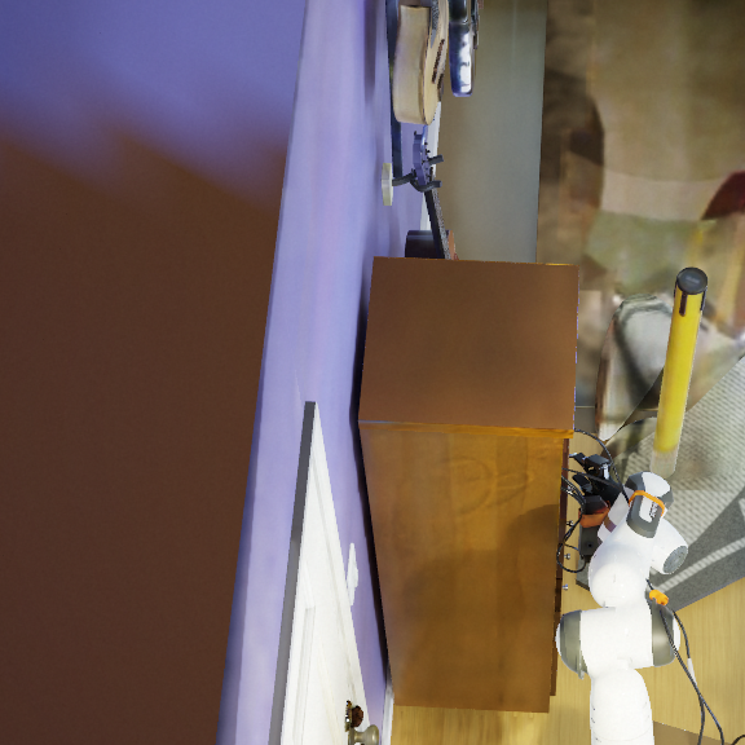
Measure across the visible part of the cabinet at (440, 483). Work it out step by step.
Actual size ≈ 38.4 cm
Opposite edges: (366, 480), (559, 488)
Size in the image = √((559 − 366)² + (488 − 480)²) = 193 px
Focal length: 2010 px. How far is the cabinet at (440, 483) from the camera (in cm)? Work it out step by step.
Distance = focal length × actual size ÷ size in the image = 2010 × 38.4 ÷ 193 = 399.9 cm
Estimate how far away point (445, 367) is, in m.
3.832
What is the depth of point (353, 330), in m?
3.839
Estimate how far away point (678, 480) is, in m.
5.297
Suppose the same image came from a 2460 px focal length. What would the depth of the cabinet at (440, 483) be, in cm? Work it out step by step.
Distance = focal length × actual size ÷ size in the image = 2460 × 38.4 ÷ 193 = 489.5 cm
